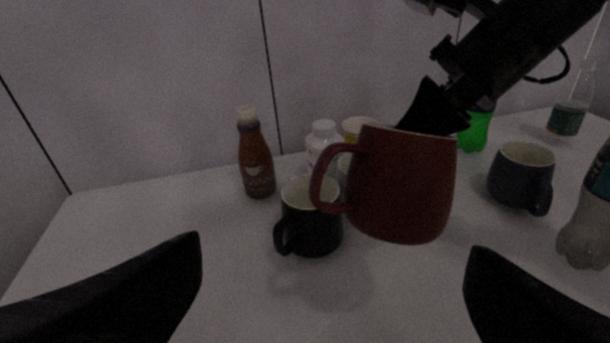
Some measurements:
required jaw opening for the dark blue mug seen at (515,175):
9.5 centimetres
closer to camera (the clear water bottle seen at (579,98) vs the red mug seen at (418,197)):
the red mug
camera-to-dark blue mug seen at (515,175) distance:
49.0 centimetres
